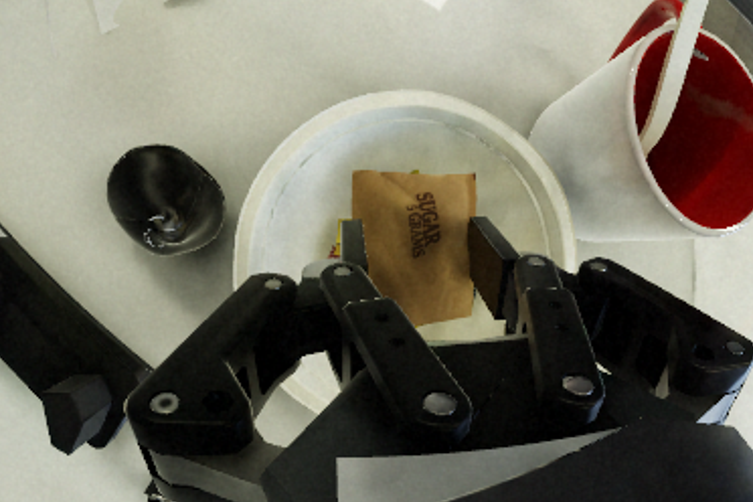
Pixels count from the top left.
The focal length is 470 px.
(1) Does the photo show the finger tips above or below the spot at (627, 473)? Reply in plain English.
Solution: In the photo, the finger tips are above the spot at (627, 473).
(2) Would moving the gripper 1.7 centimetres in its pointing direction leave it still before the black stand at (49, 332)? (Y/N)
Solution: Y
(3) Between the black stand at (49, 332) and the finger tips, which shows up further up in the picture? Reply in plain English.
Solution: The finger tips are further up in the picture.
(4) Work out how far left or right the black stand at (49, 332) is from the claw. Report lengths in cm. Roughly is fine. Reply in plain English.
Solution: Lining my fingers up with the black stand at (49, 332) takes a sideways move of 20 centimetres to the left.
